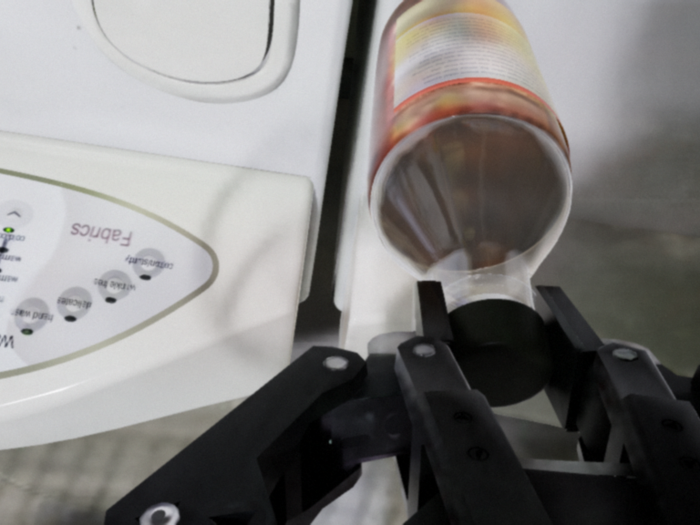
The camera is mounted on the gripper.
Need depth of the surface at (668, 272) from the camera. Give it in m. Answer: Depth: 0.408 m.
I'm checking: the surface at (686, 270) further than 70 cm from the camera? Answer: No.
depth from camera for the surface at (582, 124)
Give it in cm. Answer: I'd estimate 37.1 cm.
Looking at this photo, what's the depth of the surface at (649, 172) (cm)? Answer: 39.2 cm or so.
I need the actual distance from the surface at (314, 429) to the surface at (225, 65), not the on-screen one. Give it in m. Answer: Around 0.264 m, point to point.
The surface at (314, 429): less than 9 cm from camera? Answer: No.
